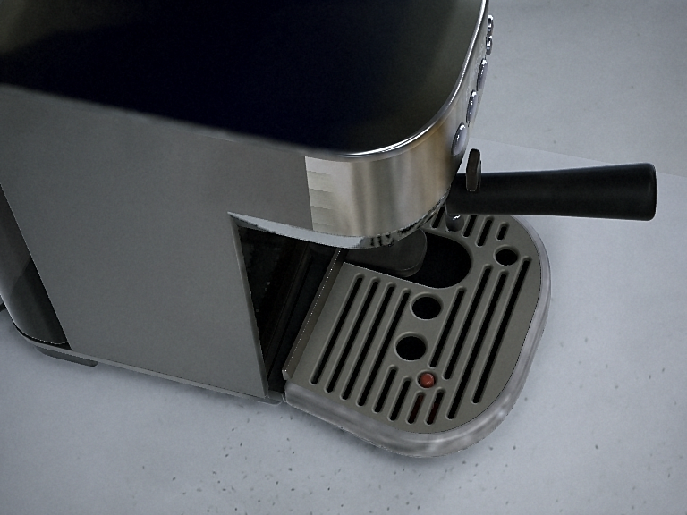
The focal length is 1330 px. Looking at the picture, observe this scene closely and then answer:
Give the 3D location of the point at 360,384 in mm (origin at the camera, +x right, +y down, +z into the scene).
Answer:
(10, 79, 829)

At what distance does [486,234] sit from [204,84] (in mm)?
332

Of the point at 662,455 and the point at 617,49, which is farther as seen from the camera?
the point at 617,49

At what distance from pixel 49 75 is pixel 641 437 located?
1.444ft

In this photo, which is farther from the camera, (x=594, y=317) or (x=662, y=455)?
(x=594, y=317)

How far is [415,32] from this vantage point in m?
0.642

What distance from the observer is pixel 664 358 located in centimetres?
87.9

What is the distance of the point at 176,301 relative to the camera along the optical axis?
0.774m

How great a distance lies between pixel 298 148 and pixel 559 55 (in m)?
0.461

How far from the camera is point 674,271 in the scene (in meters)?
0.914

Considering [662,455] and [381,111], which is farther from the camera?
[662,455]

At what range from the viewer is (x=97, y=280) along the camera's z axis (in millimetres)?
781

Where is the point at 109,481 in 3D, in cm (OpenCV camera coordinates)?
(-15.0, 14.4, 85.3)

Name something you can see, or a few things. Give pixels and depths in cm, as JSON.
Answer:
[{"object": "black portafilter handle", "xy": [616, 186], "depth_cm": 70.3}, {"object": "drip tray grid", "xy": [391, 358], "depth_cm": 83.8}]

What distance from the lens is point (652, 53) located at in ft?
3.348

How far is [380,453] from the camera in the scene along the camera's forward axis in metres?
0.853

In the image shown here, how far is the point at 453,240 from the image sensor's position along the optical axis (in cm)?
92.8

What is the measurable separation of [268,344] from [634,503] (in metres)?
0.249
